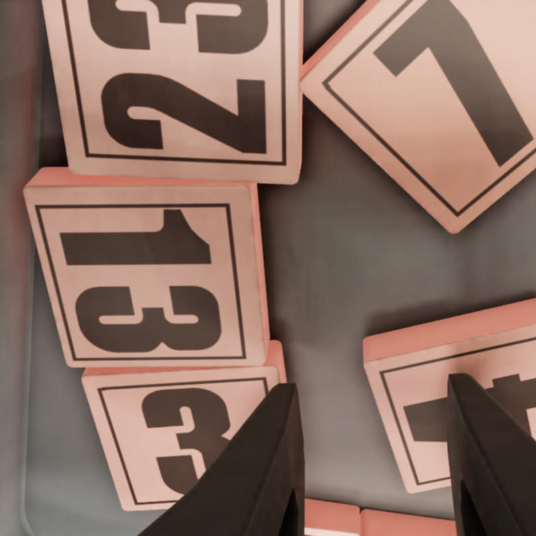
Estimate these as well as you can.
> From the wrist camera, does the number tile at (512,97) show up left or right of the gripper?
The number tile at (512,97)? right.
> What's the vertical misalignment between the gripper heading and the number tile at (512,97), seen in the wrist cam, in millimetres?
Shift 44 mm up to line up.
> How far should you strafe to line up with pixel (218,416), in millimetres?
From here, 24 mm left.
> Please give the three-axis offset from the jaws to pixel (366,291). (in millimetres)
1 mm left, 12 mm up and 14 mm forward to reach pixel (366,291).
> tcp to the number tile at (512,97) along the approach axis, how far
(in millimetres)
About 8 mm along the axis.
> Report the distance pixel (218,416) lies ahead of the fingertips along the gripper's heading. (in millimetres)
Around 7 mm forward.
